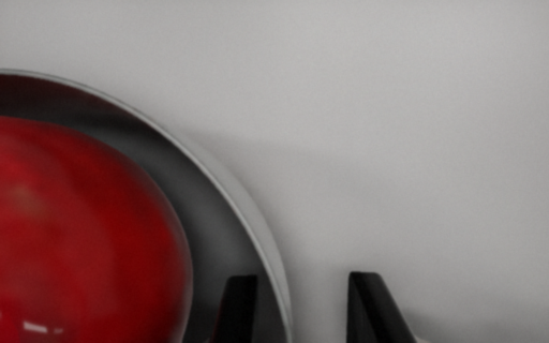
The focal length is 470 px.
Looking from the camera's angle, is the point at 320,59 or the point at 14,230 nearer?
the point at 14,230

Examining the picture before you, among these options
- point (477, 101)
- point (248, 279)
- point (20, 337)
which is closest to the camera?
point (20, 337)

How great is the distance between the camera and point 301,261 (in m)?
0.128

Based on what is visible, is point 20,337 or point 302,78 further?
point 302,78

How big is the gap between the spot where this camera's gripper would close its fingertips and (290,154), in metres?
0.043

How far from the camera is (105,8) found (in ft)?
0.431

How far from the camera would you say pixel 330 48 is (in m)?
0.121

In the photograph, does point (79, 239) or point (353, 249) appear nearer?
point (79, 239)

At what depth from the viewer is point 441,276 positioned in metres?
0.122

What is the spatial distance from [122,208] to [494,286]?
0.307 feet

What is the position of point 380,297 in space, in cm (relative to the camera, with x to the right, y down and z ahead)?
(1.9, 2.3, 8.6)

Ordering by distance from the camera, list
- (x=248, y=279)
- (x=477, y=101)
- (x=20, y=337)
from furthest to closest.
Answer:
(x=477, y=101) → (x=248, y=279) → (x=20, y=337)

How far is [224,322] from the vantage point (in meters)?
0.079

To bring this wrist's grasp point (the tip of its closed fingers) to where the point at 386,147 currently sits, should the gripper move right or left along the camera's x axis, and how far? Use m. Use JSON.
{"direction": "right", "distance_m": 0.023}

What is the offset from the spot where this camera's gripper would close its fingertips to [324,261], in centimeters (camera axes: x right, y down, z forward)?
(0.7, -0.8, 2.5)

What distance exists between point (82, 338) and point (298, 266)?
0.227 feet

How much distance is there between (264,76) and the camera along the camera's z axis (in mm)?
125

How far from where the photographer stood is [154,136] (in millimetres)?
126

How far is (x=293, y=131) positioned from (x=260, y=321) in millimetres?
53

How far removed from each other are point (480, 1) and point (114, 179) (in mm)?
94

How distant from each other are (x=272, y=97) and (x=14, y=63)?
78mm

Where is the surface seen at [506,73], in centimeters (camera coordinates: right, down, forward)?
(5.7, -2.4, 11.4)

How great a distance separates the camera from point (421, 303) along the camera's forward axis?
124mm

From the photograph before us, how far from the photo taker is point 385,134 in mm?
121

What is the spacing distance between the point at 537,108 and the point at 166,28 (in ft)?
0.320

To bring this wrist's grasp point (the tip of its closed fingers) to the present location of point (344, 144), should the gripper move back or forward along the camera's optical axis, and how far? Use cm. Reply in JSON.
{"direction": "forward", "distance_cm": 2.0}

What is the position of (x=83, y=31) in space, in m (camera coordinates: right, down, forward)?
(-0.054, -0.040, 0.133)
